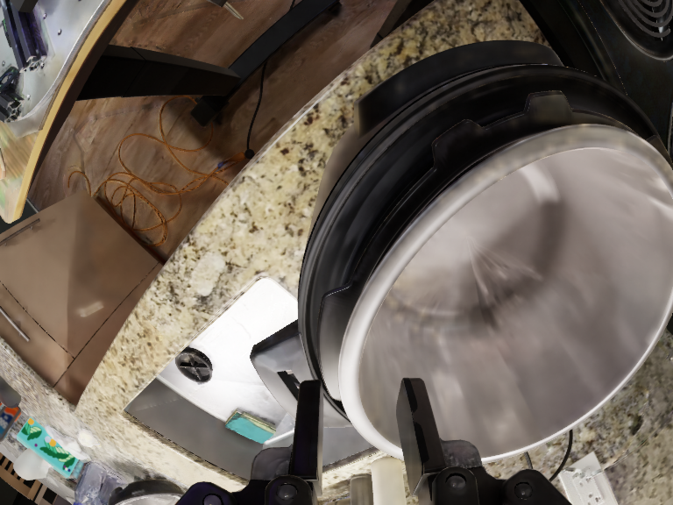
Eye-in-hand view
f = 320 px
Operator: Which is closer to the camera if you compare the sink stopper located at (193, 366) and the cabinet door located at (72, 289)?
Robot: It's the sink stopper.
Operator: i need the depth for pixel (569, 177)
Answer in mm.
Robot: Looks like 179 mm.
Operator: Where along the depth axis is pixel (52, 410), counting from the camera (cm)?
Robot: Somewhere near 54.2 cm.
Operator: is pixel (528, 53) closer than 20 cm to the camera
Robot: yes
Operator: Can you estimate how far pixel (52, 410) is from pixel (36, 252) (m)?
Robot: It's about 0.494 m.
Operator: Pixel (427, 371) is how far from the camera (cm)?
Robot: 22.1 cm from the camera.
